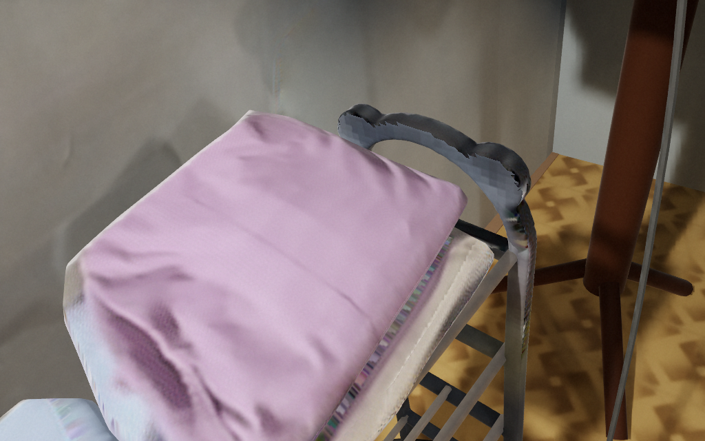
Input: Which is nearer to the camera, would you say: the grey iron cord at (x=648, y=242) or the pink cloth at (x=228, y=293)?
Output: the pink cloth
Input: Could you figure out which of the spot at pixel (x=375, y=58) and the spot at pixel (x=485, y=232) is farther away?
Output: the spot at pixel (x=375, y=58)
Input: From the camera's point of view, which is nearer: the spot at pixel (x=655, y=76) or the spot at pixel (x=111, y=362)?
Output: the spot at pixel (x=111, y=362)
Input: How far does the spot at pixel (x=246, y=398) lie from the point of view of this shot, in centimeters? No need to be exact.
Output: 27 centimetres
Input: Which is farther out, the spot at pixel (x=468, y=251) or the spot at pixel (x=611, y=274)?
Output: the spot at pixel (x=611, y=274)
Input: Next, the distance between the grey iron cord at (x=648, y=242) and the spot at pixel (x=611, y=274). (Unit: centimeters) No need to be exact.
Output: 54 centimetres
